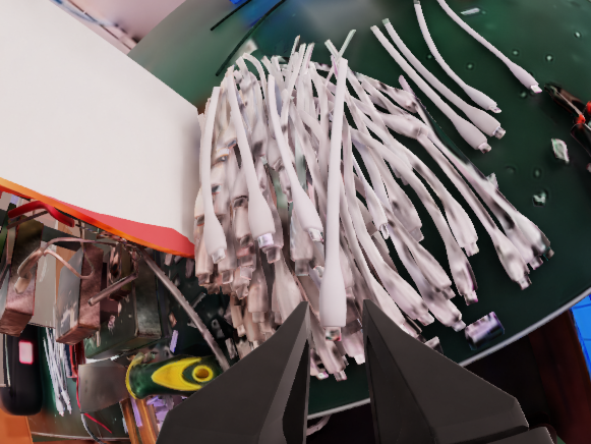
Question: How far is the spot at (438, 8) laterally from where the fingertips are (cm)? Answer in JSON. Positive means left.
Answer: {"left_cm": -11.7}

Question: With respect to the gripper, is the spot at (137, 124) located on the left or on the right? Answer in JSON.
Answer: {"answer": "left"}

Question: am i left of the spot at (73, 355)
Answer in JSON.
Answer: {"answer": false}

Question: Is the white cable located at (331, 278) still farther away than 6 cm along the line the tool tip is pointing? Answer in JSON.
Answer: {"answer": false}

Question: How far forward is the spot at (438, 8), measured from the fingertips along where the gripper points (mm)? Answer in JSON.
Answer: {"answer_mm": 228}

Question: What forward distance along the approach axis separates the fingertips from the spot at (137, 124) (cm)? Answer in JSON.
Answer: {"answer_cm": 12.8}

